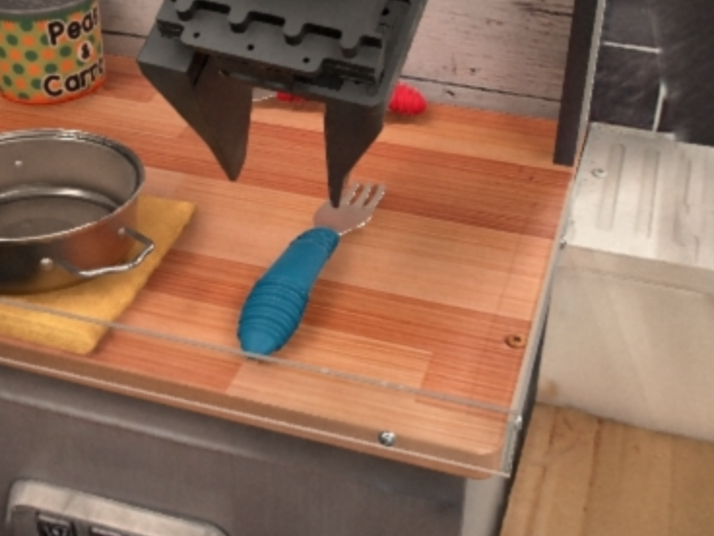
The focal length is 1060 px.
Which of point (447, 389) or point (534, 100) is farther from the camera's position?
point (534, 100)

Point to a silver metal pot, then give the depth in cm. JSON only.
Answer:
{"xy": [10, 195], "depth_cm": 50.1}

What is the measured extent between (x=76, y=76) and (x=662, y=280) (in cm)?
35.0

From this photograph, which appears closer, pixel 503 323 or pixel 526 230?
pixel 503 323

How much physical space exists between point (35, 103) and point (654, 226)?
1.189ft

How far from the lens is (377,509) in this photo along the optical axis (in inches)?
17.66

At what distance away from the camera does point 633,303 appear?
0.614m

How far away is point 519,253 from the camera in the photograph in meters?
0.486

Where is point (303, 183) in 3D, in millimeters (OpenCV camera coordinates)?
(-27, -43, 534)

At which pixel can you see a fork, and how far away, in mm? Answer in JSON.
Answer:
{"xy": [299, 272], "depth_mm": 439}

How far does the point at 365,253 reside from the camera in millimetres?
485

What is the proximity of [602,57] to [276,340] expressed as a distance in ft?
1.187

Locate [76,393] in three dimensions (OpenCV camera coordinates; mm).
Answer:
(-125, 56, 468)

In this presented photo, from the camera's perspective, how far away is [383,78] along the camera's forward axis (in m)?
0.358

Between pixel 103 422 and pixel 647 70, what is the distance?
410mm

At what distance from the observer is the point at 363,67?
34.8 centimetres

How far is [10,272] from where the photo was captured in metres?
0.424

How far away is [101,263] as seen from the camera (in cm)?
44.3

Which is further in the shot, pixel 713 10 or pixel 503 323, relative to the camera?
pixel 713 10
